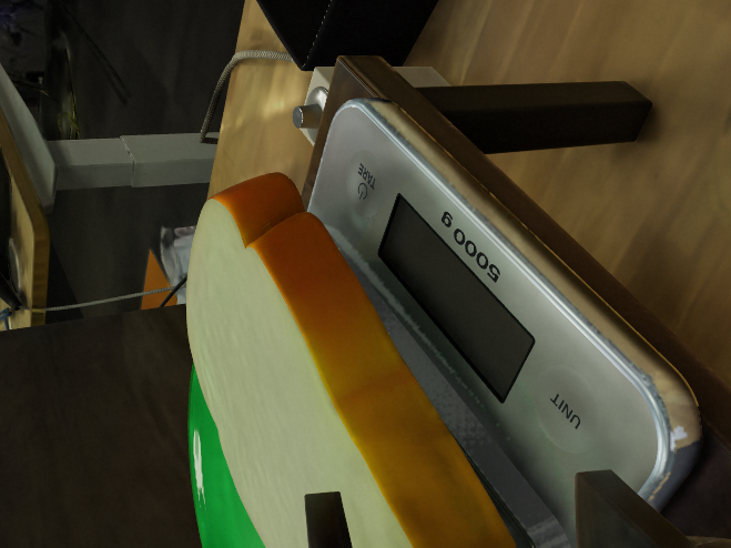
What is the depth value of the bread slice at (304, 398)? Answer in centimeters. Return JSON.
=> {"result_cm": 21.0}
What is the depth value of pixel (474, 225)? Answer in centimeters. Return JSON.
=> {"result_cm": 22.1}
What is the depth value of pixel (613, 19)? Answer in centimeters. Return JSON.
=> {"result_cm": 37.5}
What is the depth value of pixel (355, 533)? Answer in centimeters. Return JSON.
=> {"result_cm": 20.0}
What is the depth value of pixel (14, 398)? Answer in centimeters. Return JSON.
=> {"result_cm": 57.7}
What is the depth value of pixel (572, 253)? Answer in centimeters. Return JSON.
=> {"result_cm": 23.5}
